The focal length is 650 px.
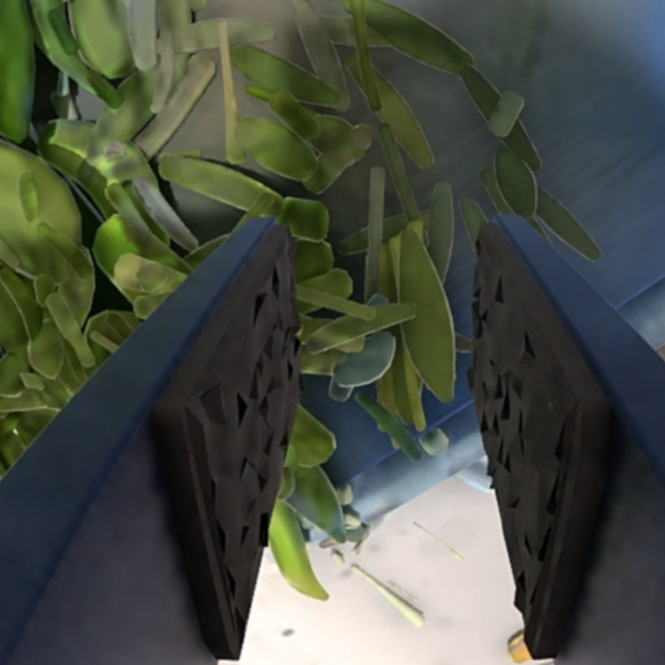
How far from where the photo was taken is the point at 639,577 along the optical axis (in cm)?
3.1

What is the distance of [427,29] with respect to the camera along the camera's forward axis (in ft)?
0.373

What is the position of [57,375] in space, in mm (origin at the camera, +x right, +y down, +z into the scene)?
(-51, 7, 113)

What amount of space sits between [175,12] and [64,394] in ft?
0.244

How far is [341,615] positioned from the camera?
0.210 m

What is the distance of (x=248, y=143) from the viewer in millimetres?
122

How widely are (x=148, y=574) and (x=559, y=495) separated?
28mm

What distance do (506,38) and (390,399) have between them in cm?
8.0

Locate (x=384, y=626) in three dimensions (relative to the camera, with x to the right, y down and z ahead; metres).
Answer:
(0.017, 0.103, 0.211)

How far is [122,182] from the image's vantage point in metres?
0.123

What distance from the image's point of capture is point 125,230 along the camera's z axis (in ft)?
0.376

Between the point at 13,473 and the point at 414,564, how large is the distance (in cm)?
18.4

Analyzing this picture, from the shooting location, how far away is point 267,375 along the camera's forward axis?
69 mm

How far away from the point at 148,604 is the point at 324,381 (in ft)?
0.361

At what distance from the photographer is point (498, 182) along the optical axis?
4.86 inches

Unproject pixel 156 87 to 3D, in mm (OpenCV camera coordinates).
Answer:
(-34, -47, 115)

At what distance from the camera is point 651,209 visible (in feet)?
0.408
